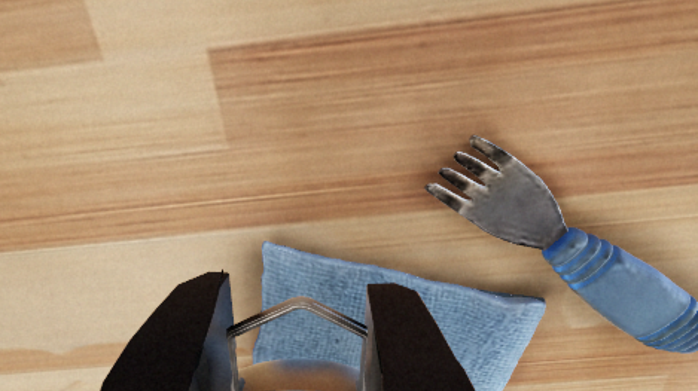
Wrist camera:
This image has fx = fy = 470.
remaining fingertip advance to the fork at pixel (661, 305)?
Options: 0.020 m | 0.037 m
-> 0.037 m
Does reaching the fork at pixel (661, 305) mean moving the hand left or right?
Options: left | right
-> right
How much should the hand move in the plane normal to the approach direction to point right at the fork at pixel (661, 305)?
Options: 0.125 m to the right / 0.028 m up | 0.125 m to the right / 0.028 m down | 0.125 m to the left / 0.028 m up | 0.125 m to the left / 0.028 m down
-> 0.125 m to the right / 0.028 m down
